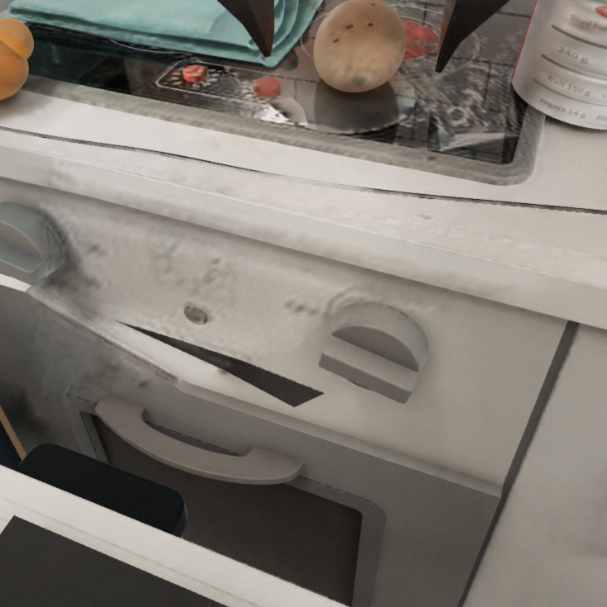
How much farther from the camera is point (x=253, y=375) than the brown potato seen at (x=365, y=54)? 0.067 metres
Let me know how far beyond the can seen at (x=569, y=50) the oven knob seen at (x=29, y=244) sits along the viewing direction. 0.045 metres
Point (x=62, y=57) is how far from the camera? 0.323 metres
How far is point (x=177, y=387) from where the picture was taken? 0.356 metres
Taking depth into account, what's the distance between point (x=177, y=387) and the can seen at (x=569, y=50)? 0.246 metres
